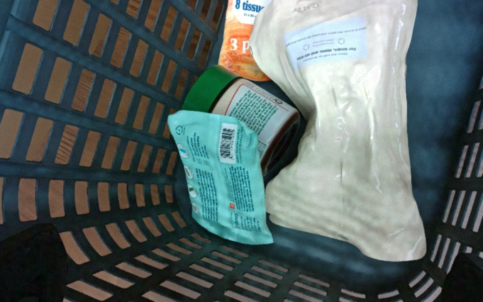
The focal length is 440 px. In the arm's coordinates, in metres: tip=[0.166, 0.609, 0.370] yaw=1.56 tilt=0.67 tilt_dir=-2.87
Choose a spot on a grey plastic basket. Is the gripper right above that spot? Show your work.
Grey plastic basket: pixel (459, 73)
Going straight down, the gripper lands at: (332, 215)
Error right in the picture ≈ 0.103 m
Error up in the picture ≈ 0.122 m
Picture right, in the arm's axes = (cos(yaw), sin(yaw)) = (cos(1.56), sin(1.56)) = (0.011, 1.000)
Picture up, in the arm's axes = (-sin(yaw), cos(yaw)) = (-1.000, 0.011)
Move = error right * picture right + error up * picture up = 0.103 * (0.011, 1.000) + 0.122 * (-1.000, 0.011) = (-0.121, 0.104) m
New position = tip + move = (0.166, 0.609) + (-0.121, 0.104) = (0.045, 0.713) m
Distance to move = sqrt((-0.121)^2 + 0.104^2) = 0.160 m
Lined up (within 0.02 m)? 0.160 >= 0.02, so no
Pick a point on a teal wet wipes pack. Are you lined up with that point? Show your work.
Teal wet wipes pack: pixel (239, 190)
Going straight down, the gripper lands at: (332, 215)
Error right in the picture ≈ -0.070 m
Error up in the picture ≈ 0.018 m
Picture right, in the arm's axes = (cos(yaw), sin(yaw)) = (cos(1.56), sin(1.56)) = (0.011, 1.000)
Picture up, in the arm's axes = (-sin(yaw), cos(yaw)) = (-1.000, 0.011)
Move = error right * picture right + error up * picture up = -0.070 * (0.011, 1.000) + 0.018 * (-1.000, 0.011) = (-0.019, -0.070) m
New position = tip + move = (0.166, 0.609) + (-0.019, -0.070) = (0.147, 0.539) m
Distance to move = sqrt((-0.019)^2 + (-0.070)^2) = 0.073 m
Lined up (within 0.02 m)? 0.073 >= 0.02, so no
